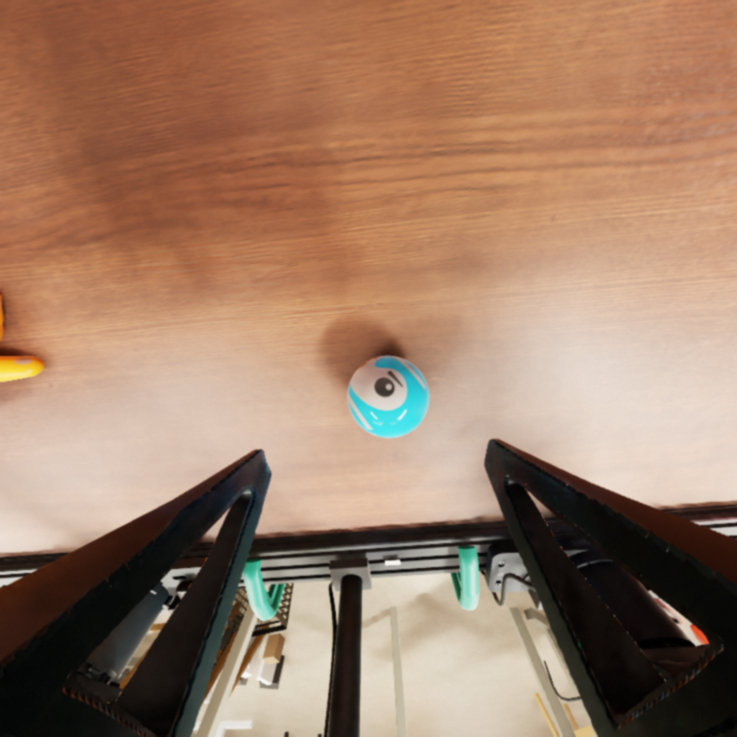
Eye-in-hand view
Operator: Report the depth value at the spot at (458, 387). Give it in cm. Answer in a sentence.
Robot: The depth is 19.7 cm.
Operator: What's the distance between the spot at (374, 442) and the spot at (566, 527) in cm? Tell me briefly.
Robot: roughly 22.7 cm
Operator: Is the spot at (374, 442) less than 40 cm from the camera? (Y/N)
Robot: Y
Operator: Which one is more distant from the lens: the spot at (42, 680) or the spot at (543, 331)? Answer in a sentence.
Robot: It's the spot at (543, 331).
Operator: If you measured from the camera, would the spot at (421, 483) or the spot at (452, 103) be closer? Tell me briefly.
Robot: The spot at (452, 103), it seems.
